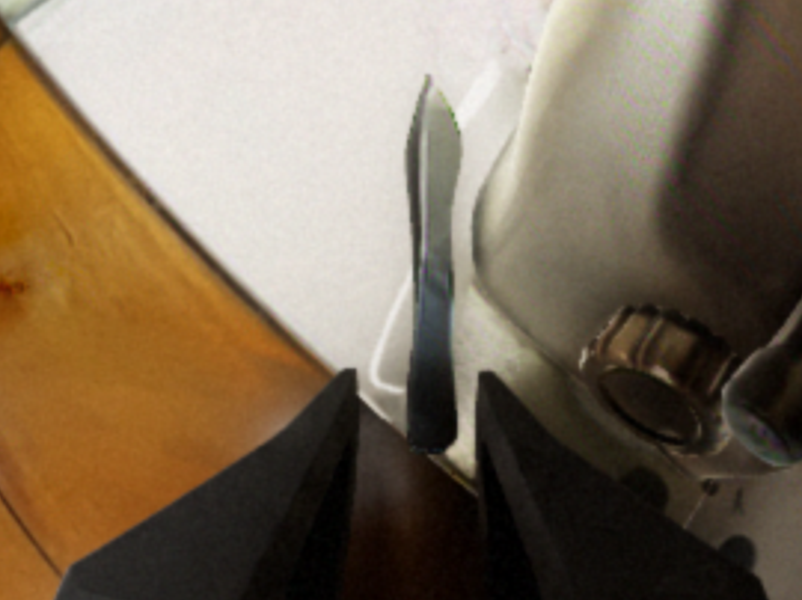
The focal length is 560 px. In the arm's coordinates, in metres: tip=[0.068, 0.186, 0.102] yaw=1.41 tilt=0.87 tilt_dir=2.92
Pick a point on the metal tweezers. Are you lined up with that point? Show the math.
Metal tweezers: pixel (426, 176)
Going straight down, the gripper lands at: (413, 398)
Offset right in the image ~ 0.002 m
Offset up in the image ~ 0.057 m
Image right, in the arm's axes = (cos(yaw), sin(yaw)) = (cos(1.41), sin(1.41)) = (0.160, 0.987)
Image up, in the arm's axes = (-sin(yaw), cos(yaw)) = (-0.987, 0.160)
Move = offset right * image right + offset up * image up = 0.002 * (0.160, 0.987) + 0.057 * (-0.987, 0.160) = (-0.056, 0.011) m
New position = tip + move = (0.068, 0.186) + (-0.056, 0.011) = (0.012, 0.197) m
Length of the move = sqrt((-0.056)**2 + 0.011**2) = 0.057 m
Lined up (within 0.02 m)? 0.057 >= 0.02, so no
